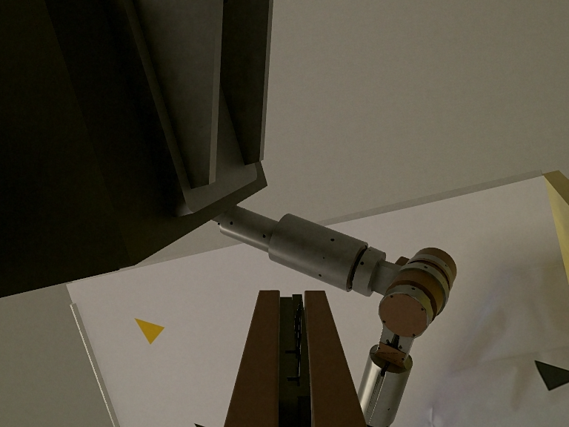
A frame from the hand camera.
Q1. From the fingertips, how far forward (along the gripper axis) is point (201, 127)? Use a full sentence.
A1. Along the tool axis, point (201, 127) sits beyond the tool tip by 0.307 meters.

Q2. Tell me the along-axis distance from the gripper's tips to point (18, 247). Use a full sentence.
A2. The forward offset of point (18, 247) from the gripper's fingertips along the approach axis is 0.248 meters.

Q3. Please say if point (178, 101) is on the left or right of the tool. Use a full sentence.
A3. To line up with point (178, 101), the gripper must shift left.

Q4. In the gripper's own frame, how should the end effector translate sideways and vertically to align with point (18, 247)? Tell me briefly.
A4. You'd move 0.168 meters left and 0.080 meters down.

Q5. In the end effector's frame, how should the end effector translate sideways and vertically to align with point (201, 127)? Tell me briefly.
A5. Shift 0.058 meters left and 0.017 meters down.

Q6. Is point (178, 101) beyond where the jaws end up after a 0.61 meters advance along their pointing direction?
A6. no

